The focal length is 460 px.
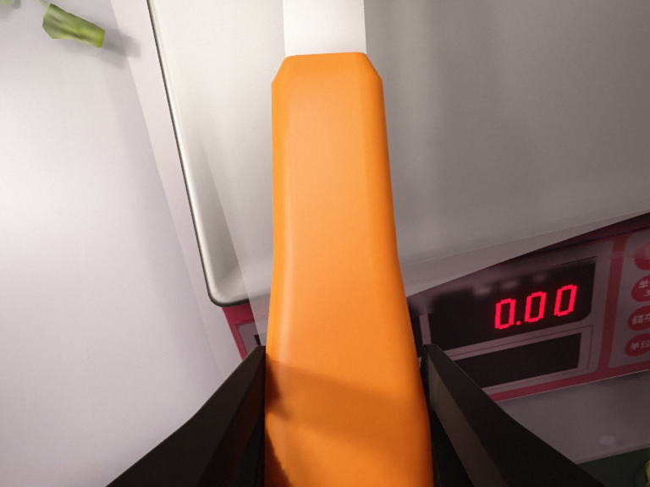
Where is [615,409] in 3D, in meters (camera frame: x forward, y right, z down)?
(0.269, 0.169, 0.097)

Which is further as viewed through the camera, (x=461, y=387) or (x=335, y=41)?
(x=335, y=41)

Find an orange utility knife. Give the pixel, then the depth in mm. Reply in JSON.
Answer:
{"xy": [359, 361], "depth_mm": 99}

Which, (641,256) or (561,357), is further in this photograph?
(561,357)

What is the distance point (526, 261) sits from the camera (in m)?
0.187

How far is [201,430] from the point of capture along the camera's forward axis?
7.3cm

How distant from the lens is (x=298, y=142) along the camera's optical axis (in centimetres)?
10.3

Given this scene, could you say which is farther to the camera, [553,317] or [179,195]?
[179,195]

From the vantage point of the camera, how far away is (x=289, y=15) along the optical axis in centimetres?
11.2

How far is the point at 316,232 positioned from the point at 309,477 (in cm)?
5.2

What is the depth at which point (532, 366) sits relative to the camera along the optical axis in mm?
217

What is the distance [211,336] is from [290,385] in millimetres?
192

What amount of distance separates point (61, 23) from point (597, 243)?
0.974 ft

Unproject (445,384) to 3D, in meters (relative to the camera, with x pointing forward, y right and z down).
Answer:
(0.087, 0.023, 0.026)

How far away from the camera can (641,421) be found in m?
0.269

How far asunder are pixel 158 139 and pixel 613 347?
0.263 m

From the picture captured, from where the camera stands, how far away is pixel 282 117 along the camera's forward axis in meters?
0.104

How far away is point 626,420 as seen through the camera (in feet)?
0.884
